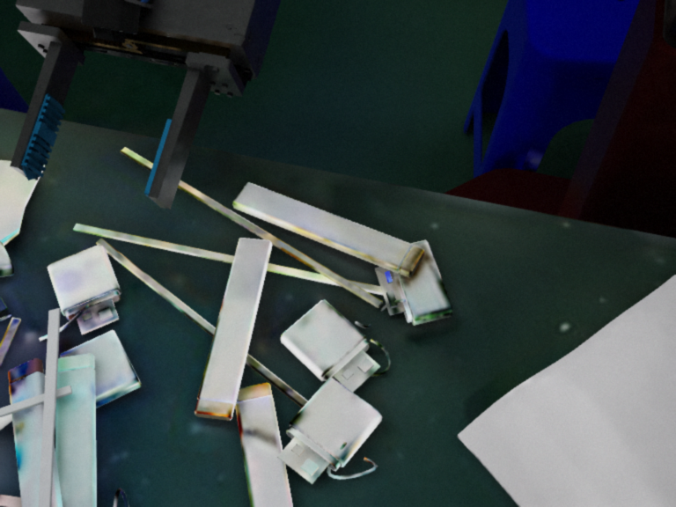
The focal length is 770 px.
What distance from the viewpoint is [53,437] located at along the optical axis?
44.9 cm

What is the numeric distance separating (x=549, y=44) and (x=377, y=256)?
717mm

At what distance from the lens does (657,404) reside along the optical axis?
1.569 ft

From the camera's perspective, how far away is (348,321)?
505 millimetres

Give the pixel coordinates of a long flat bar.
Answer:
(28,451)

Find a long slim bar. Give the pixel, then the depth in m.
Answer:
(218, 379), 0.480 m

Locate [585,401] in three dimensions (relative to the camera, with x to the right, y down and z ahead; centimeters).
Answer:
(15.4, 9.2, 48.0)

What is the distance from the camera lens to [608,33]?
1.118 m

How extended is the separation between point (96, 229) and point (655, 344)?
39.3 cm

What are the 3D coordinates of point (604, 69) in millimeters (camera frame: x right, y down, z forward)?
(378, -262, 1097)

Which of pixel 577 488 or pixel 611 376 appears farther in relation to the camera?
pixel 611 376

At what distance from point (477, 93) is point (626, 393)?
110.2cm

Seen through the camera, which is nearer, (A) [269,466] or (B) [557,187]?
(A) [269,466]

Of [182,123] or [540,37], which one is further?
[540,37]

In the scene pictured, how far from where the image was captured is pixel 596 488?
451 millimetres

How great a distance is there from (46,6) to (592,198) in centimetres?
48.4

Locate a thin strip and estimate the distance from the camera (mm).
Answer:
[311, 262], 538 mm

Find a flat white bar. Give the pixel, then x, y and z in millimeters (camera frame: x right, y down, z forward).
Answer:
[269, 482], at (-40, 135, 453)

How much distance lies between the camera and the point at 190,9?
1.461 ft

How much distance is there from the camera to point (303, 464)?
454mm

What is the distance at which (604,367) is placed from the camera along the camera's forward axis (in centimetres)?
49.2
